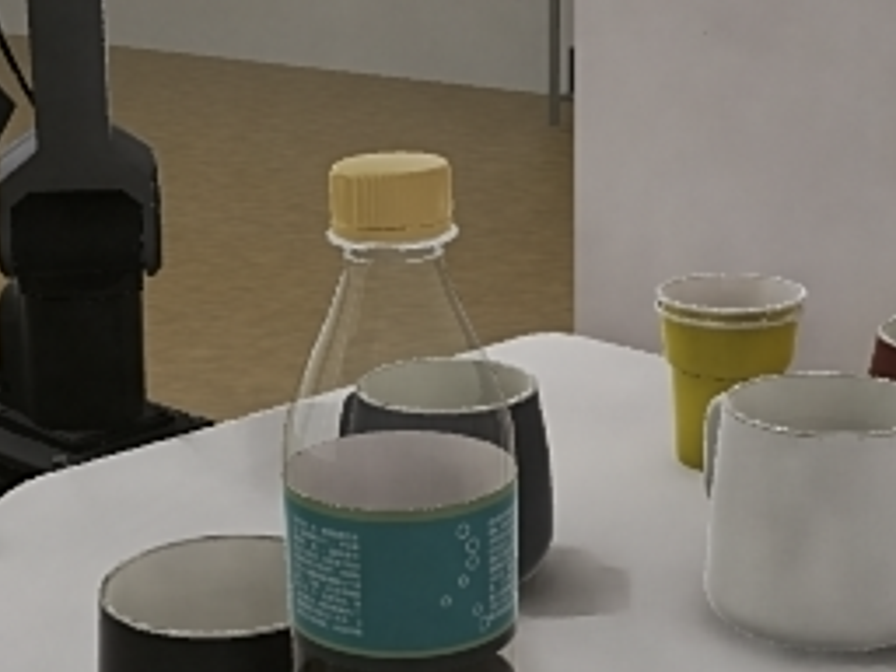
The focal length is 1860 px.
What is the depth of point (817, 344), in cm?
104.4
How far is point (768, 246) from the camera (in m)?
1.056
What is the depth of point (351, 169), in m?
0.459
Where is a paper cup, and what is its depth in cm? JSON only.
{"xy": [743, 288], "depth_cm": 95.5}
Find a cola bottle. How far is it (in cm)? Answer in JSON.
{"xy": [376, 439], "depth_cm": 45.9}
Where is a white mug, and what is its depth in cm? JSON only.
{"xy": [866, 491], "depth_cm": 71.3}
